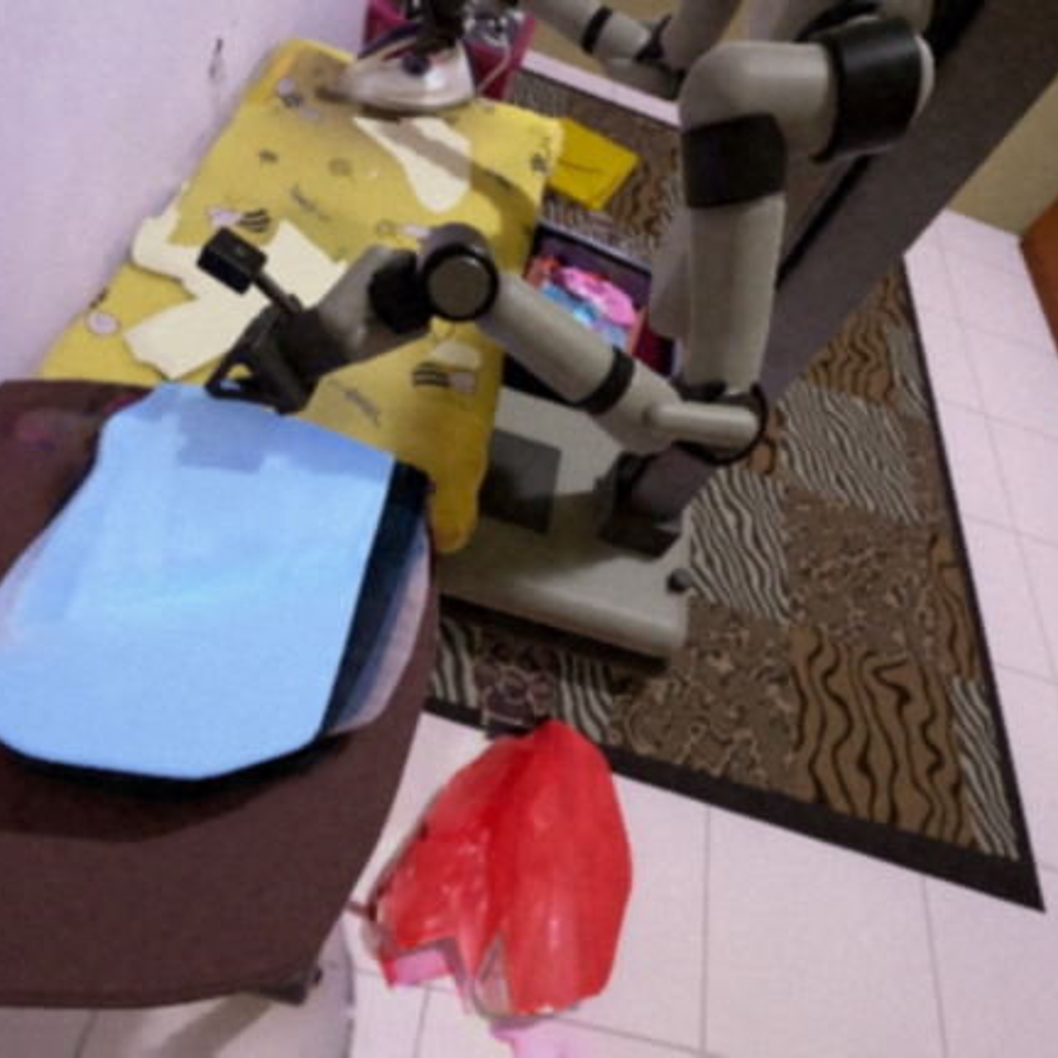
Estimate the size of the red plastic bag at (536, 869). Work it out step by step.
Physical size ~ 37.4 cm
Endpoints: (467, 969), (608, 767)
Size in pixels = sqrt((608 - 467)**2 + (969 - 767)**2) = 246 px
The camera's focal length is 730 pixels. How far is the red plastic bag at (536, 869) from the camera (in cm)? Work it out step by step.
Depth = focal length * physical size / size in pixels = 730 * 37.4 / 246 = 111.0 cm
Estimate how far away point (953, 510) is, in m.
1.897
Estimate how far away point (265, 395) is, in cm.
63.9
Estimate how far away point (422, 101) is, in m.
1.318
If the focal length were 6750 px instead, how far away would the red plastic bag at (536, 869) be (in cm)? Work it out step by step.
Depth = focal length * physical size / size in pixels = 6750 * 37.4 / 246 = 1026.2 cm
